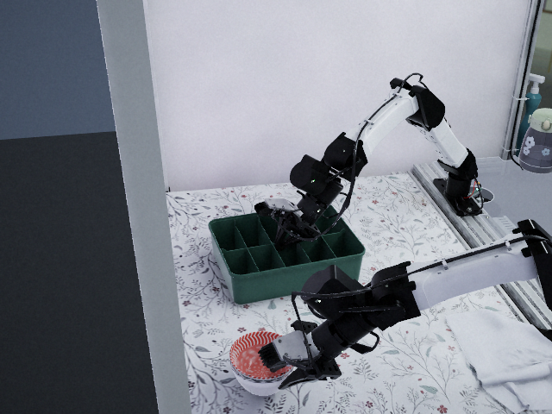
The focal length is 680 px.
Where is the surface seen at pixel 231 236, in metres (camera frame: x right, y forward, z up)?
(-0.105, 1.617, -0.070)

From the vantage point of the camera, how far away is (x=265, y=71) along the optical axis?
71.22 inches

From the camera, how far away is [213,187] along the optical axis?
1.95 meters

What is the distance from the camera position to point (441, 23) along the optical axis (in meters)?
1.83

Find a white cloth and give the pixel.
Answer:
(525, 353)

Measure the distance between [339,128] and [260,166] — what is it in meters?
0.25

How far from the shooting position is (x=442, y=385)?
1.25 m

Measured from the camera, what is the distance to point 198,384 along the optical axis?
4.095 feet

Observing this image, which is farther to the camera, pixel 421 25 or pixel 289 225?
pixel 421 25

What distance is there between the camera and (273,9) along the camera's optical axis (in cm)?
173.3

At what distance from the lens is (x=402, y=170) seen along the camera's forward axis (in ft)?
6.70

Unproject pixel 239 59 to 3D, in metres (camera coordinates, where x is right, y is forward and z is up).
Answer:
(-0.095, 1.781, 0.383)

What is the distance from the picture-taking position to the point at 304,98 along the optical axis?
1.87 m

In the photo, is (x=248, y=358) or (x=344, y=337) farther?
(x=248, y=358)

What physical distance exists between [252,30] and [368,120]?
45.0 centimetres

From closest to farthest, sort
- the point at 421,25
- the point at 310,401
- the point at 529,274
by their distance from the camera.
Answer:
the point at 529,274, the point at 310,401, the point at 421,25

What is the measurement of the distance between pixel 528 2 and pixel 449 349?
1.04 m

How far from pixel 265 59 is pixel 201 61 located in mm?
167
